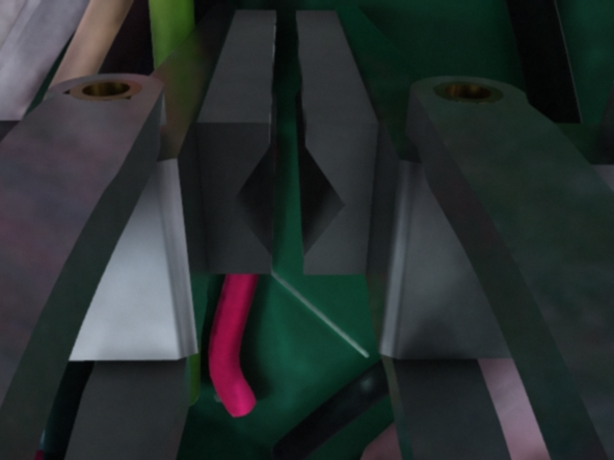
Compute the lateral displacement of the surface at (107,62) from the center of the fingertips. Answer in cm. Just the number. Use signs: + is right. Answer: -3.7
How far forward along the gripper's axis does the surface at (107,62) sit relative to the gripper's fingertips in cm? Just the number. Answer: 0.5
